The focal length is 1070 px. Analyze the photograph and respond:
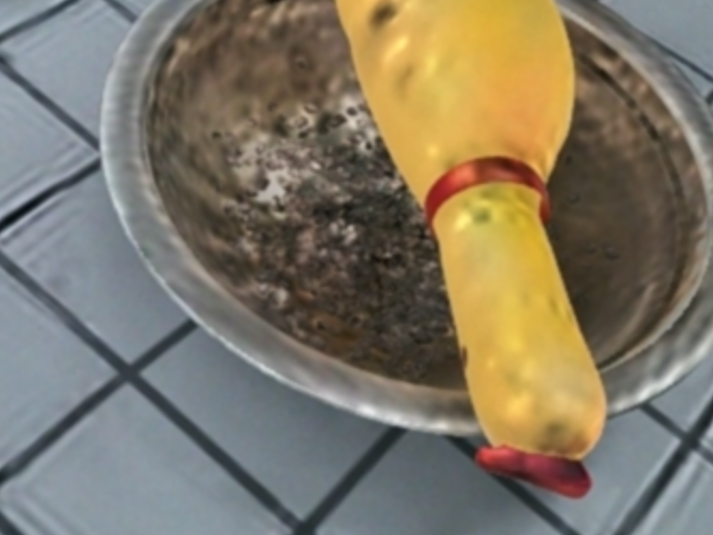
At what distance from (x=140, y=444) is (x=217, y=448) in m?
0.015

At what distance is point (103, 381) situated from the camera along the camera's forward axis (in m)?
0.219

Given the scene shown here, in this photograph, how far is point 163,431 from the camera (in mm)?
216

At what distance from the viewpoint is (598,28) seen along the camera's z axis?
25.3 centimetres

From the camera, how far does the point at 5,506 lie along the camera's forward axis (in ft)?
0.658

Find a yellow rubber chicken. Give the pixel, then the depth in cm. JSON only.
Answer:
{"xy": [452, 60], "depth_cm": 18.9}

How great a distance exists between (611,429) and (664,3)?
6.24 inches

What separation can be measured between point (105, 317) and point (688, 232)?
125mm

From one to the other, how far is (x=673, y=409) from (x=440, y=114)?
9.8 centimetres

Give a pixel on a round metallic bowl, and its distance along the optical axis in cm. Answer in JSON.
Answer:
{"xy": [228, 82], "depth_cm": 24.4}

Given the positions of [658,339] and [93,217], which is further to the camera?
[93,217]

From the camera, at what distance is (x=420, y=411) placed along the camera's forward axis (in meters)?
0.181

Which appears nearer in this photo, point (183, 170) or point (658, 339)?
point (658, 339)

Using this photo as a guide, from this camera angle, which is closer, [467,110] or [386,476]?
[467,110]

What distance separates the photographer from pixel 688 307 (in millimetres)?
207

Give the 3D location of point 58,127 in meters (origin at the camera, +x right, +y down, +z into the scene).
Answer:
(-0.072, -0.034, 0.257)

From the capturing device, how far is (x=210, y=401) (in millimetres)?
222

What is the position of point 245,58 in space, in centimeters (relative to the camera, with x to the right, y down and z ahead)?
(-2.6, -4.9, 24.7)

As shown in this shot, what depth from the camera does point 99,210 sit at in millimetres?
245
